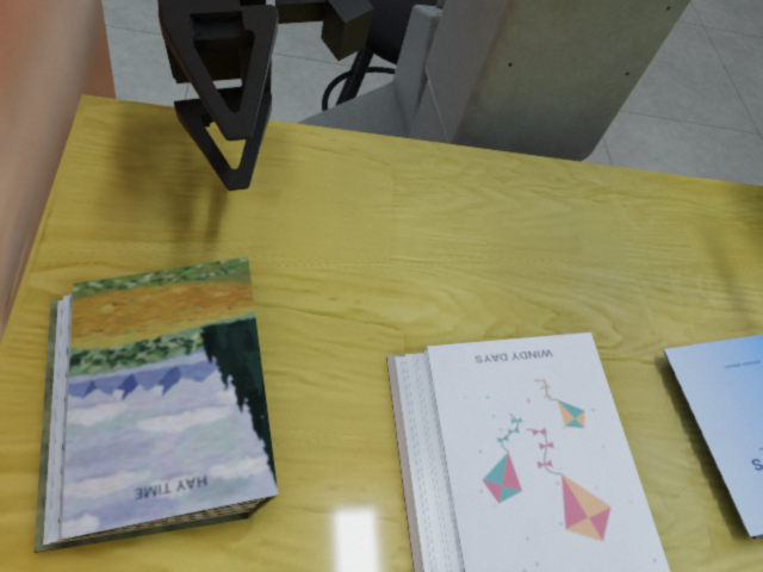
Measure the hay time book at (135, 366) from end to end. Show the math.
True size ≈ 17.5 cm
Edges: (124, 275), (157, 533)
Size in the image = √((157 - 124)² + (533 - 275)²) = 260 px
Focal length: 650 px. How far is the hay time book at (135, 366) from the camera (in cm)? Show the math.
Depth = focal length · true size / size in the image = 650 · 17.5 / 260 = 43.8 cm
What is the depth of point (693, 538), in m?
0.466
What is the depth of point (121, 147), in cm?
55.7
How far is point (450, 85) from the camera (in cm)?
73.4
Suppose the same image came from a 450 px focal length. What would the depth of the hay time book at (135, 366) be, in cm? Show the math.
Depth = focal length · true size / size in the image = 450 · 17.5 / 260 = 30.3 cm
